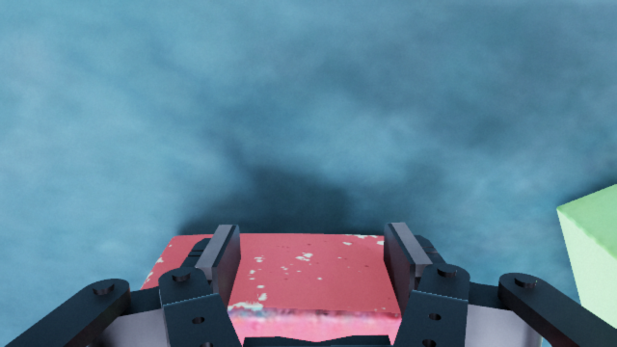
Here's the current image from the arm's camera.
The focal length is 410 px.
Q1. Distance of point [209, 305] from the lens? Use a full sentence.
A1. The estimated depth of point [209, 305] from the camera is 3.5 inches.

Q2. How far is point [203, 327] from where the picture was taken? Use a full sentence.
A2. From where the picture was taken, point [203, 327] is about 3.2 inches away.

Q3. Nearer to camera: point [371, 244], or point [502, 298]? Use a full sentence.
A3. Between point [371, 244] and point [502, 298], the one closer to the camera is point [502, 298].

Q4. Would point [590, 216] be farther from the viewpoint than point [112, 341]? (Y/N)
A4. Y

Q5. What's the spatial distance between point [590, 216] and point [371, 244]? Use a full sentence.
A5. Point [590, 216] and point [371, 244] sit about 3.5 inches from each other.

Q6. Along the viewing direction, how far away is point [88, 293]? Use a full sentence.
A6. From the lens, point [88, 293] is about 4.1 inches away.

